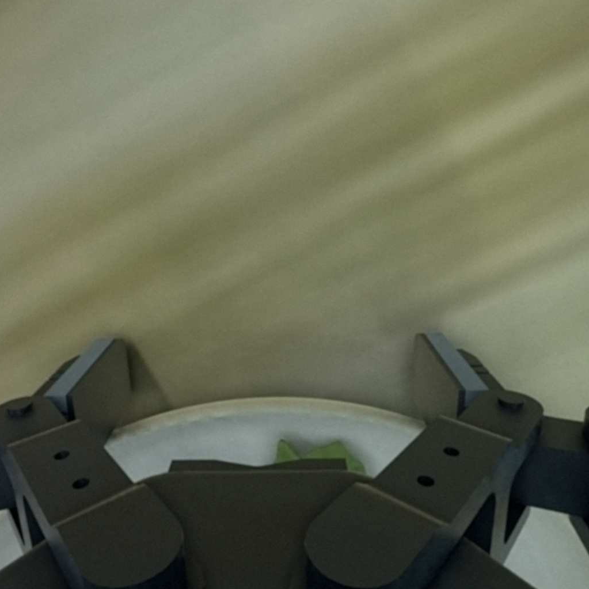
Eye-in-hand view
Question: In this picture, how far from the camera is the spot at (29, 107)?
Answer: 5.0 inches from the camera.

Question: What's the straight distance from the spot at (448, 273) over to the spot at (29, 107)?
Answer: roughly 4.9 inches

Question: what is distance of the spot at (514, 238) to the camera
Answer: Somewhere near 5.7 inches.

Question: The spot at (225, 198) is how far from the camera?
Answer: Its depth is about 5.4 inches.

Question: Work out how far the spot at (236, 362) is from the camera's viewpoint.
Answer: 6.0 inches, roughly.

Question: How far off is the spot at (533, 584) from whoever took this picture?
Answer: The depth is 6.9 inches.

